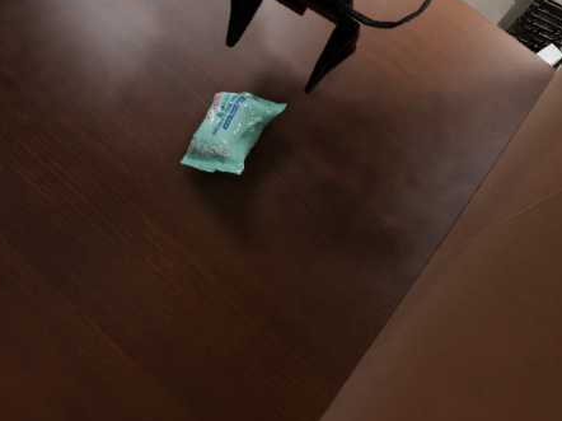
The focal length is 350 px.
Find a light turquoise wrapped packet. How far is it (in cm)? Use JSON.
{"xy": [233, 130], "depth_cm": 37.0}
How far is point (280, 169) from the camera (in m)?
0.41
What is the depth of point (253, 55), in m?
0.45
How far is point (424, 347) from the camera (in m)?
0.24
